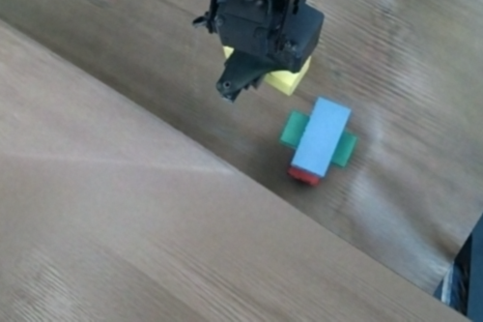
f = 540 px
Seen from the camera, the blue cuboid at (320,124) lies at a depth of forty-four centimetres.
Physically, the blue cuboid at (320,124) is about six centimetres in length.
The real width of the blue cuboid at (320,124) is roughly three centimetres.
